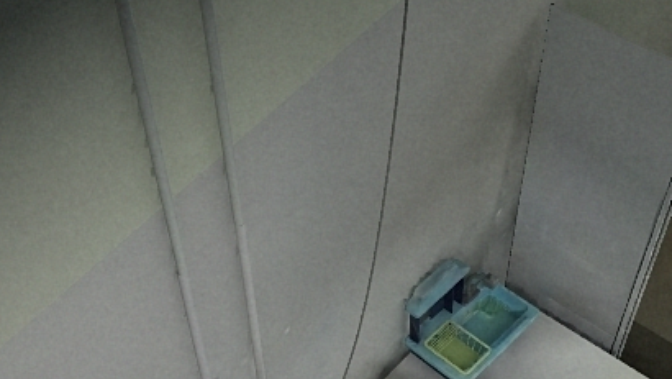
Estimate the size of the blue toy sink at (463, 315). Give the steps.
True size ≈ 35.3 cm
Opposite edges: (420, 359), (498, 281)
Size in pixels = sqrt((498 - 420)^2 + (359 - 281)^2) = 110 px
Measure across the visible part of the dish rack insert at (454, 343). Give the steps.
True size ≈ 18.6 cm
Opposite edges: (436, 330), (480, 363)
Size in pixels = sqrt((480 - 436)^2 + (363 - 330)^2) = 55 px
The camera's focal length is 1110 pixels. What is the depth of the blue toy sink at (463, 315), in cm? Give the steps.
Depth = focal length * true size / size in pixels = 1110 * 35.3 / 110 = 356.2 cm
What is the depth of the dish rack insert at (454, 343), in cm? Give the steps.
Depth = focal length * true size / size in pixels = 1110 * 18.6 / 55 = 375.4 cm
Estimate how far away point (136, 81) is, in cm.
191.8
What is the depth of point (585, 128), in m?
3.290
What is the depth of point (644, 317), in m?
3.992
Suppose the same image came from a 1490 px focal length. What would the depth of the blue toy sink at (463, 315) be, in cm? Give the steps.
Depth = focal length * true size / size in pixels = 1490 * 35.3 / 110 = 478.2 cm
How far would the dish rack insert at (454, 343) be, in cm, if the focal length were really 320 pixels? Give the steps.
Depth = focal length * true size / size in pixels = 320 * 18.6 / 55 = 108.2 cm
